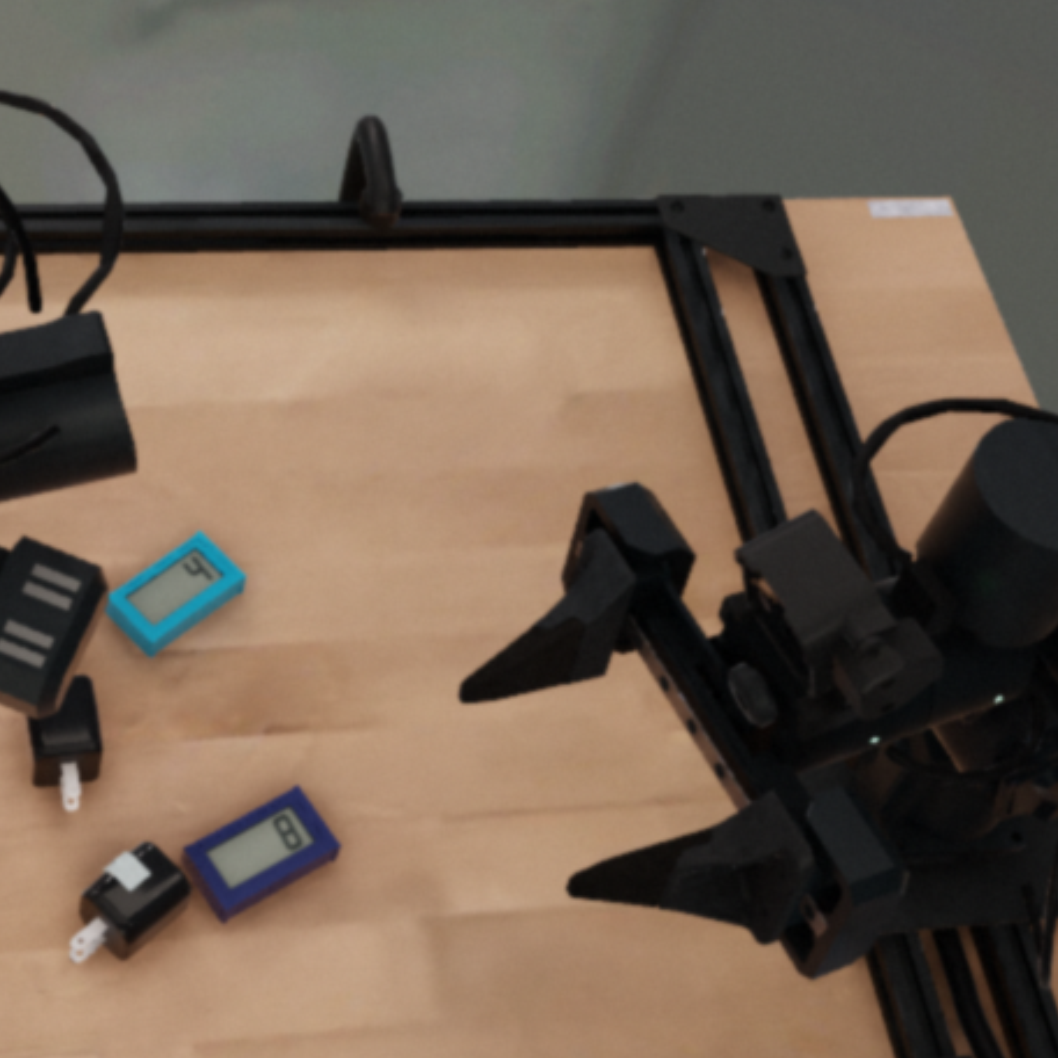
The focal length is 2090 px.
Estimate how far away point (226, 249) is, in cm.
112.2
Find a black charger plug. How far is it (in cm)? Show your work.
Location: (135, 899)
Opposite edges: (72, 962), (171, 863)
Apparent span = √((171 − 72)² + (962 − 863)²) = 140 px
Physical span ≈ 5.8 cm
Distance from the camera = focal length × physical span ÷ apparent span = 2090 × 5.8 ÷ 140 = 86.6 cm
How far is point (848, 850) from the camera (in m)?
0.687
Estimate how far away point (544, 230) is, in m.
1.149
